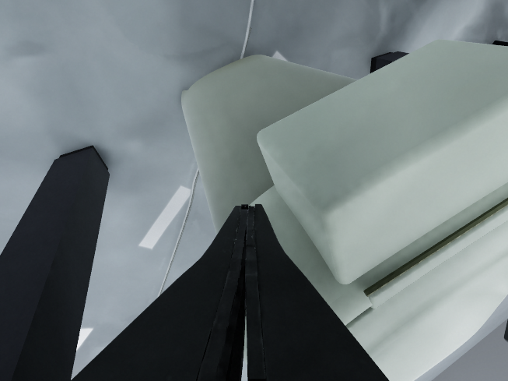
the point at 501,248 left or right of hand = Right.
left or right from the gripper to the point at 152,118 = Left.
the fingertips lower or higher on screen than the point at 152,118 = Lower.
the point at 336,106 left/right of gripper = Right.
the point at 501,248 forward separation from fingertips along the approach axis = 0.6 cm.
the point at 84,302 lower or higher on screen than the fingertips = Lower.
